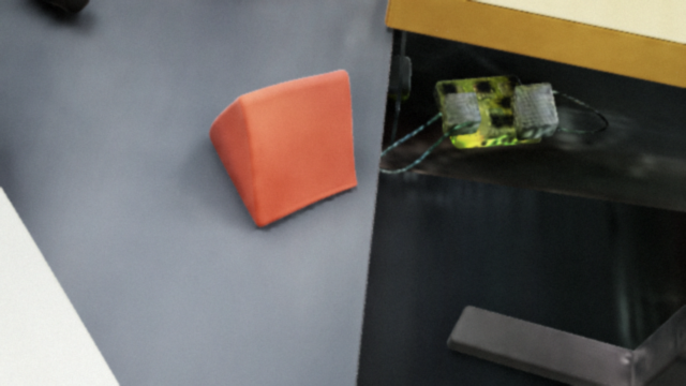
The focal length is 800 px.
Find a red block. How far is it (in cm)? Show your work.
Position in the image: (283, 132)
Endpoints: (227, 171), (351, 117)
Size in pixels = sqrt((351 - 227)^2 + (171 - 117)^2) = 135 px
True size ≈ 5.2 cm
Distance = focal length * true size / size in pixels = 800 * 5.2 / 135 = 30.8 cm
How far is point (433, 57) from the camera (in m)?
1.334
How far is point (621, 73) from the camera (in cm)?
35.7
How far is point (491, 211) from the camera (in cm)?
118.1
